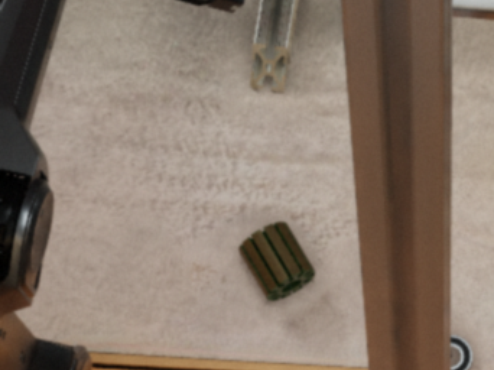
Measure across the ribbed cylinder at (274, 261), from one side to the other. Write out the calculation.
Actual span ≈ 3.9 cm
Edges: (252, 275), (300, 247)
Apparent span = √((300 - 252)² + (275 - 247)²) = 56 px
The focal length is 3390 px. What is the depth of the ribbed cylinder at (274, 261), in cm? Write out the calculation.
Depth = focal length × actual span / apparent span = 3390 × 3.9 / 56 = 236.1 cm
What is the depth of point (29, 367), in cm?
222.5
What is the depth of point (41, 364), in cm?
223.0
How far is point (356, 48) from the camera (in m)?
1.32
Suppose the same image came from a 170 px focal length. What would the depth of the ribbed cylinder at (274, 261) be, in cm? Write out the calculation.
Depth = focal length × actual span / apparent span = 170 × 3.9 / 56 = 11.8 cm
